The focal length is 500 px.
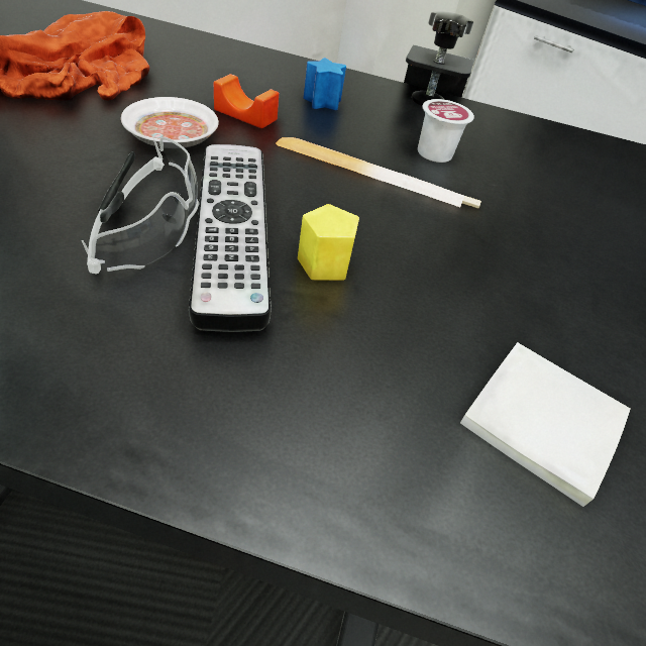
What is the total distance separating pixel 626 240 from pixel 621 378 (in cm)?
18.0

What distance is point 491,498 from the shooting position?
268 millimetres

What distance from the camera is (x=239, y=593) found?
3.210 ft

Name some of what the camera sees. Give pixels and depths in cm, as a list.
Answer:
- orange cloth (97, 48): 53.7 cm
- clear safety glasses (170, 222): 35.1 cm
- white coffee pod (441, 139): 49.3 cm
- remote control (238, 199): 38.5 cm
- small dish (144, 122): 47.6 cm
- yellow pentagon block (320, 231): 34.1 cm

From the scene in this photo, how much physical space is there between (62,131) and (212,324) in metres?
0.285

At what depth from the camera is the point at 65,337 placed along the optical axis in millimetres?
301

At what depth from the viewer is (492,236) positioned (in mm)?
435

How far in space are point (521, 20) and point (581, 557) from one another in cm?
171.3

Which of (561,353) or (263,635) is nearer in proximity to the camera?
(561,353)

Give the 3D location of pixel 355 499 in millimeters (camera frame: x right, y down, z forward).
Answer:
(17, 90, 257)

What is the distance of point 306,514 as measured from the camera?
0.249m

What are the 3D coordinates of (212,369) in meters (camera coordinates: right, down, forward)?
(-0.066, 0.028, 0.300)

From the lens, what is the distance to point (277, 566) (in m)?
0.233

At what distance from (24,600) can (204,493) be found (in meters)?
0.930

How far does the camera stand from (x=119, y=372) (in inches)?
11.41

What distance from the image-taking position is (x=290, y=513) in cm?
24.8

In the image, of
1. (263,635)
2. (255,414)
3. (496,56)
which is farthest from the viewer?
(496,56)

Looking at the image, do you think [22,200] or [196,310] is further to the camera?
[22,200]
